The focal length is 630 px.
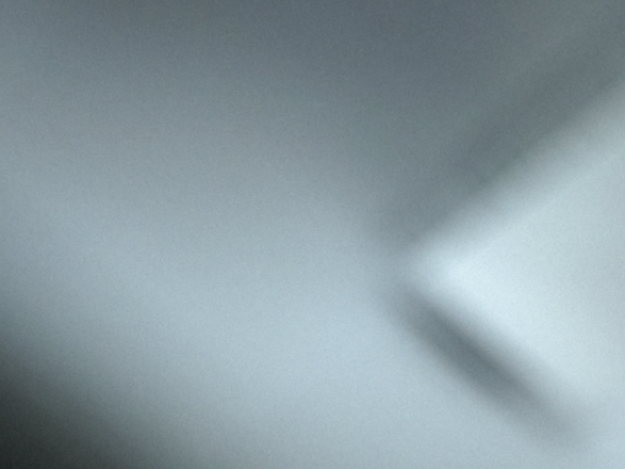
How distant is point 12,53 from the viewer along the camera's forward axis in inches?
8.11

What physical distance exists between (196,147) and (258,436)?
13.4 centimetres

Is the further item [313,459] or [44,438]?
[44,438]

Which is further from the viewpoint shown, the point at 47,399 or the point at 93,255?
the point at 47,399

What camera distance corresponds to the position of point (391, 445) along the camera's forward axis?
263 millimetres

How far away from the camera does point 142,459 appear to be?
298 mm

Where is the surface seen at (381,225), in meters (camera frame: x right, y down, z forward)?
(0.023, -0.003, 0.213)

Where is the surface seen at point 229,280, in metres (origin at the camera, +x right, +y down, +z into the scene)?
(-0.031, 0.017, 0.236)

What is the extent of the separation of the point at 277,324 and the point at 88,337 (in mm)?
83

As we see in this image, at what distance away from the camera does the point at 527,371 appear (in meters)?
0.232

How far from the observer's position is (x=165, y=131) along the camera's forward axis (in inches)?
8.27

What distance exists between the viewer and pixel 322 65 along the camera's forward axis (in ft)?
0.622

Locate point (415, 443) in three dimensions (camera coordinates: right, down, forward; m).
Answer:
(0.043, 0.086, 0.260)

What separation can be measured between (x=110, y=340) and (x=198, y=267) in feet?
0.194

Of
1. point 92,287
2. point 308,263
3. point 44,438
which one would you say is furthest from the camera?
point 44,438

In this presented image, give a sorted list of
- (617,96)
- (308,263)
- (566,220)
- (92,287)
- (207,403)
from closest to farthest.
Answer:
(617,96) < (566,220) < (308,263) < (92,287) < (207,403)

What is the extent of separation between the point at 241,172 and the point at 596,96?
11.2cm

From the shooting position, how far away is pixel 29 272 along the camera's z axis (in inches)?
9.93

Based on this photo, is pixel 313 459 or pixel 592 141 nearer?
pixel 592 141

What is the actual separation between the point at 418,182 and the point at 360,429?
11.5cm

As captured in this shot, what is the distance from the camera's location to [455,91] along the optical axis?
0.610ft

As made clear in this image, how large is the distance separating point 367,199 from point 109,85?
93 mm

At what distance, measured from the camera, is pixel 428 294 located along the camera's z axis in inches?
8.78
